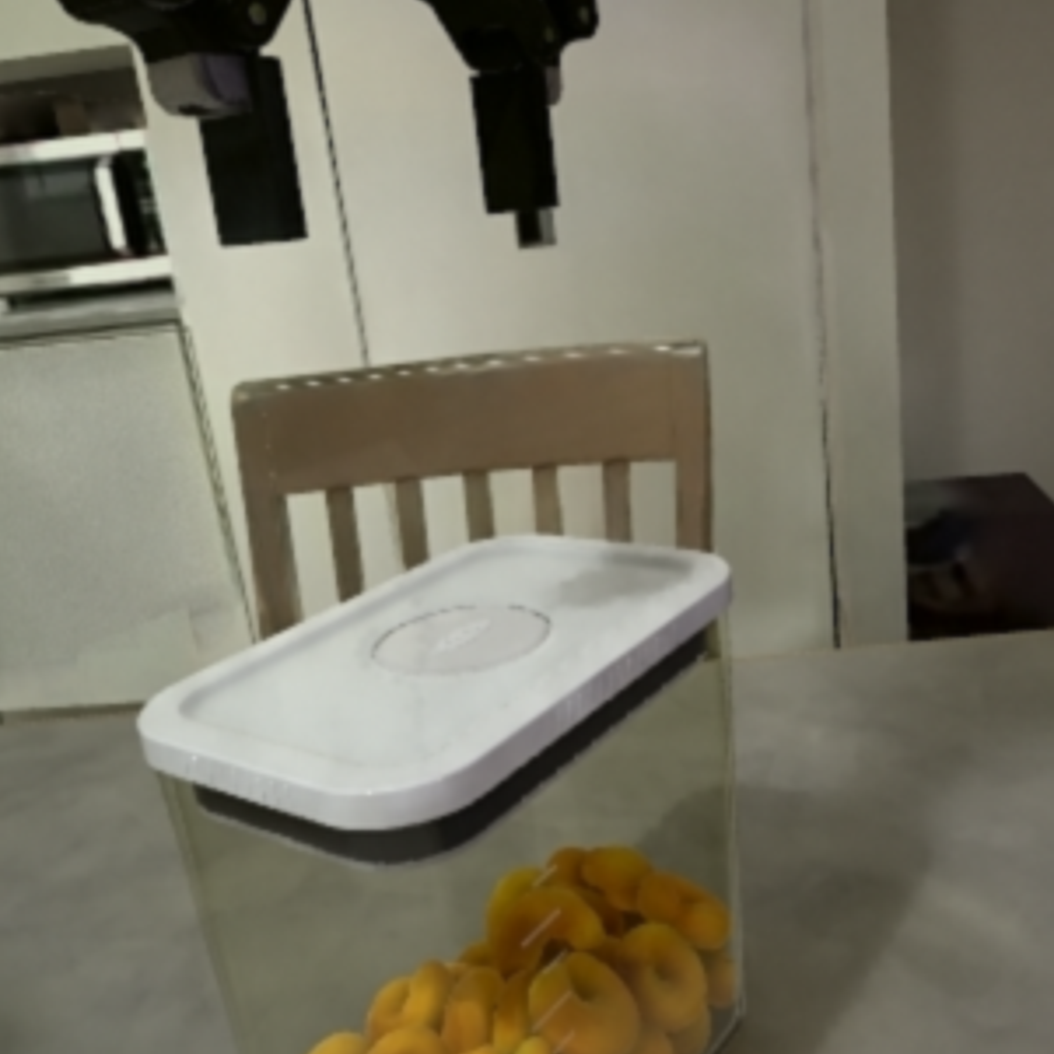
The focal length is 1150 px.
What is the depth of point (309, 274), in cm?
202.0
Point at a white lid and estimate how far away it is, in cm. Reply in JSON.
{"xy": [397, 744], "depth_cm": 26.1}
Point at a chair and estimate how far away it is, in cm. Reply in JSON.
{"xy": [463, 400], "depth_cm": 100.5}
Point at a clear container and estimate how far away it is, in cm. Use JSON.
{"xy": [569, 1017], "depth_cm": 29.3}
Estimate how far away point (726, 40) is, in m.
1.844
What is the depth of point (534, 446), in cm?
100.0
